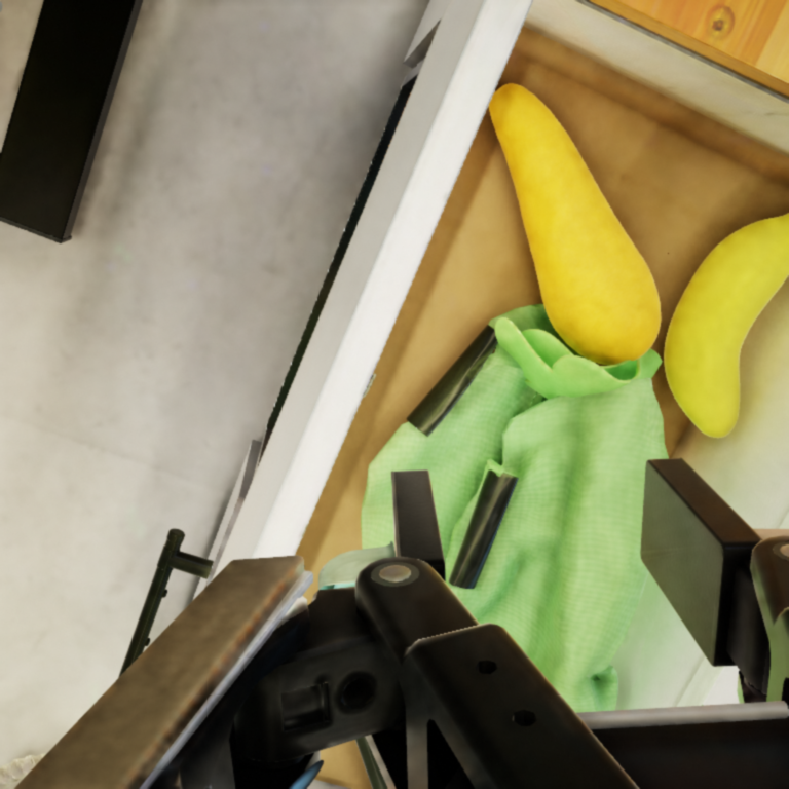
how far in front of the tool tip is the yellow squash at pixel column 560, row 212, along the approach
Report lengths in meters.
0.149 meters ahead.
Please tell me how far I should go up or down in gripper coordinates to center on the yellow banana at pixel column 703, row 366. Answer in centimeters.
It's 2.0 centimeters down in the gripper's frame.
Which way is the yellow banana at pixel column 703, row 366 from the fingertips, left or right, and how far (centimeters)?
It's 9.9 centimeters right.
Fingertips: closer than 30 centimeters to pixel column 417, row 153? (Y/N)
Y
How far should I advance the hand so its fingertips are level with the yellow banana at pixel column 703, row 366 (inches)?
I'd say 6.4 inches.
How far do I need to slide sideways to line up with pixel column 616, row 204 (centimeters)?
About 6.6 centimeters right, I think.
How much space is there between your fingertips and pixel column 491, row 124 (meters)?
Distance is 0.191 meters.
